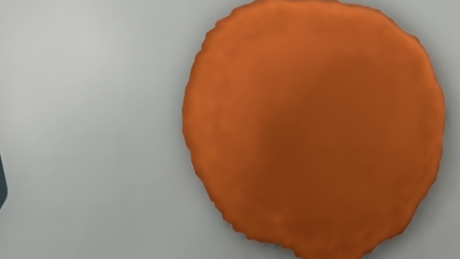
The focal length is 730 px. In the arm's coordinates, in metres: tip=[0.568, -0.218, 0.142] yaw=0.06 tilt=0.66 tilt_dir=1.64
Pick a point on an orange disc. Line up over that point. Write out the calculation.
Orange disc: at (309, 84)
Spot straight below the gripper: (306, 135)
Error right in the picture ≈ 0.001 m
Error up in the picture ≈ 0.009 m
Picture right, in the arm's axes = (cos(yaw), sin(yaw)) = (cos(0.06), sin(0.06)) = (0.998, 0.060)
Picture up, in the arm's axes = (-sin(yaw), cos(yaw)) = (-0.060, 0.998)
Move = error right × picture right + error up × picture up = 0.001 × (0.998, 0.060) + 0.009 × (-0.060, 0.998) = (0.000, 0.009) m
Target = tip + move = (0.568, -0.218) + (0.000, 0.009) = (0.568, -0.209) m
Distance to move = √(0.000² + 0.009²) = 0.009 m
Already lined up (within 0.02 m)? 0.009 < 0.02, so yes
